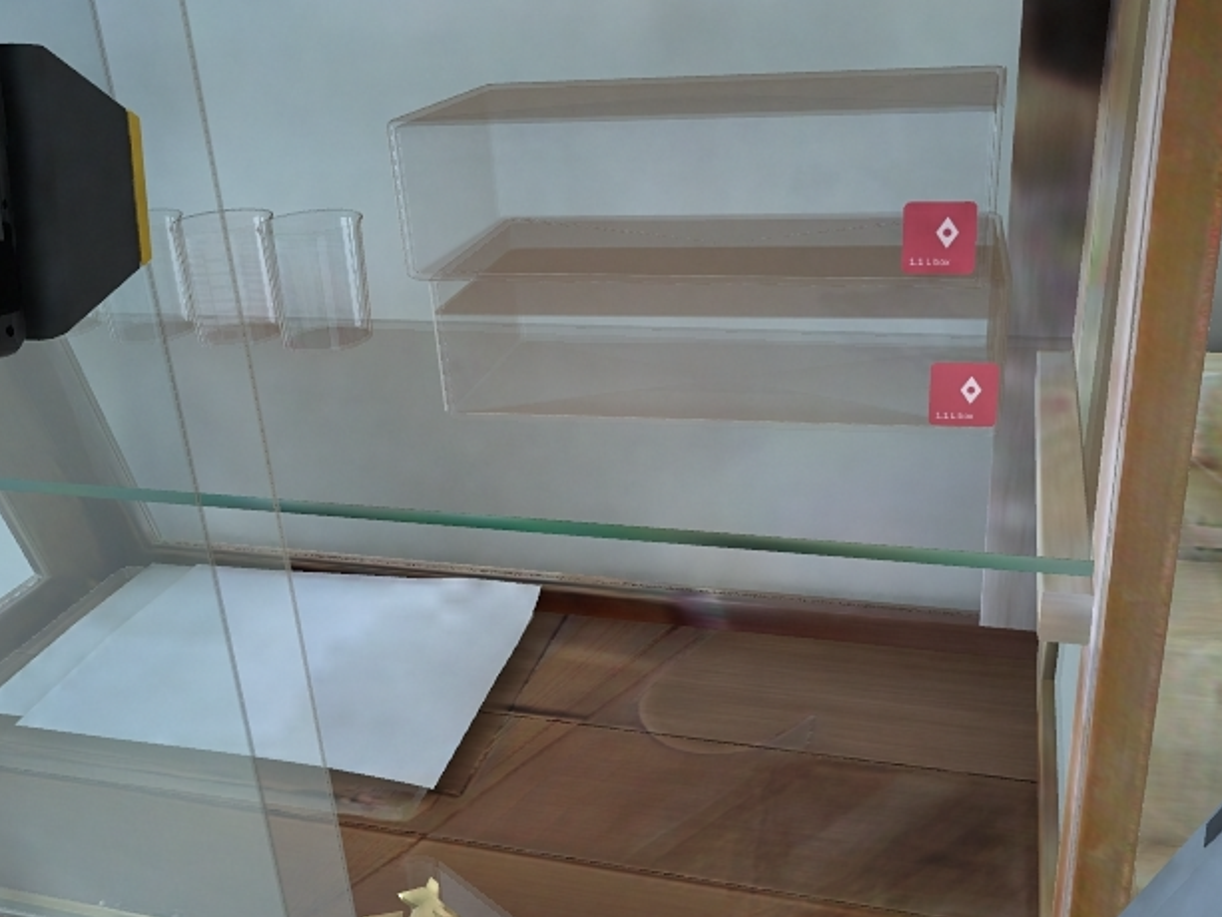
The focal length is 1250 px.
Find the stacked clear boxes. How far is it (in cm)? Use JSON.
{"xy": [583, 377], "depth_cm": 44.1}
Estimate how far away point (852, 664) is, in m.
0.631
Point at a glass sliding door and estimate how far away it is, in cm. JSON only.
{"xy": [222, 473], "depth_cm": 37.9}
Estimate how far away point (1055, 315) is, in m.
0.500
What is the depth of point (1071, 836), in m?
0.350
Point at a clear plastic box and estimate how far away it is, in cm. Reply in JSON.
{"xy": [624, 156], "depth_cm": 39.5}
